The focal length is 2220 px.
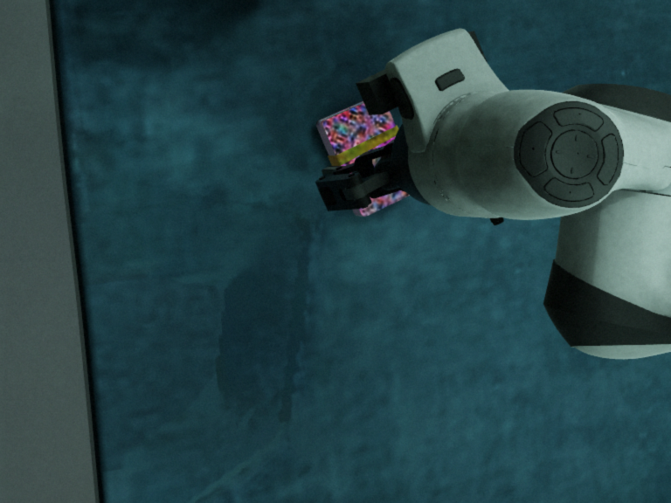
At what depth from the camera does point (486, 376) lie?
1.81 metres

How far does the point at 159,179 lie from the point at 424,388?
0.28 m

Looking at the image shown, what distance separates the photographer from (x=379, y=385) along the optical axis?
5.838ft

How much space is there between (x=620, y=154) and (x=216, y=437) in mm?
455

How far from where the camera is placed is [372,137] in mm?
1751

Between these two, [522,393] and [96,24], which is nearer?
[96,24]

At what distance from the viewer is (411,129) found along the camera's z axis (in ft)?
5.11

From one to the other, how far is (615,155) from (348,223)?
1.225ft

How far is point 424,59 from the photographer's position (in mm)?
1552

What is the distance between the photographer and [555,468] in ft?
6.04

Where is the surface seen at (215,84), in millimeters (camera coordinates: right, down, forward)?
(-93, -130, 1719)

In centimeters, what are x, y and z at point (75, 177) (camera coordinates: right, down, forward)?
(-19.7, -5.6, 168.2)

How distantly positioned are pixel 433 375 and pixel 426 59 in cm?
33.9

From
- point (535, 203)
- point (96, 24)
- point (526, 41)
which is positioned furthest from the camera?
point (526, 41)

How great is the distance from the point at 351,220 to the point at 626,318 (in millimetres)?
344

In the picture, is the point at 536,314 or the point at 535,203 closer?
the point at 535,203

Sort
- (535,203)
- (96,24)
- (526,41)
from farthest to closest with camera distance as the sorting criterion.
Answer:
(526,41)
(96,24)
(535,203)

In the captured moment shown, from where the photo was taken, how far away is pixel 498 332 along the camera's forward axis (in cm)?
181.6

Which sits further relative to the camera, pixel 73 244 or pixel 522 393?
pixel 522 393

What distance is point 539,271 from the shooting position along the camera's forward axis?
5.994 ft

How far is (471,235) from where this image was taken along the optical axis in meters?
1.80

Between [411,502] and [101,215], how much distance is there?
34.8 centimetres

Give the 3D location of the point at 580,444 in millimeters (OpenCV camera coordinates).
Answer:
(204, 161, 1849)
